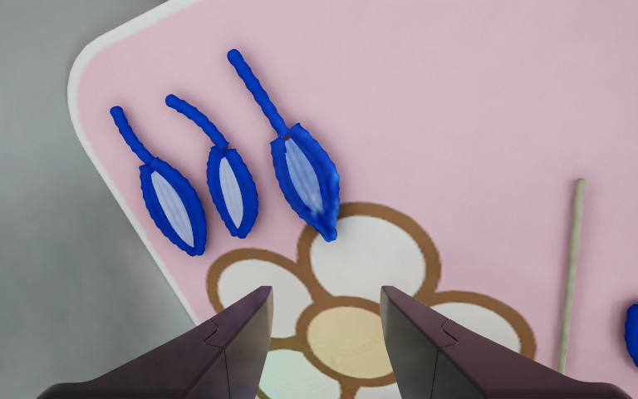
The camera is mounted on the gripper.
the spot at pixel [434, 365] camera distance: 96 mm
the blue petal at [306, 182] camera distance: 197 mm
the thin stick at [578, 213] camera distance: 175 mm
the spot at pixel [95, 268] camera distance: 233 mm
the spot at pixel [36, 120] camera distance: 207 mm
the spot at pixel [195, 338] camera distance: 98 mm
